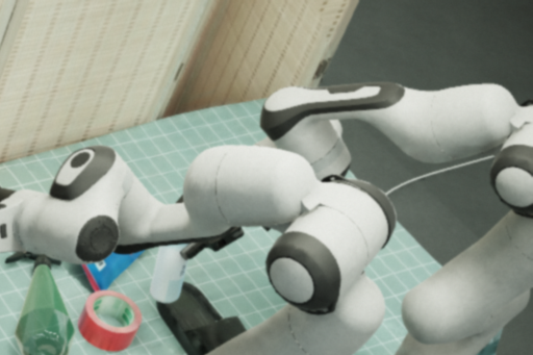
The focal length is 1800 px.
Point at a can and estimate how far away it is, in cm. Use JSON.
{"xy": [174, 272], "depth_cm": 298.9}
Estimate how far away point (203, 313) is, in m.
3.206
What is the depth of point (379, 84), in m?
2.823
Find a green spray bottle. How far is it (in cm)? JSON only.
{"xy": [37, 314], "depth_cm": 294.9}
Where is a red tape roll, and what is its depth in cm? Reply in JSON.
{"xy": [99, 333], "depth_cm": 305.8}
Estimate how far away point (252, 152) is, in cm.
239.6
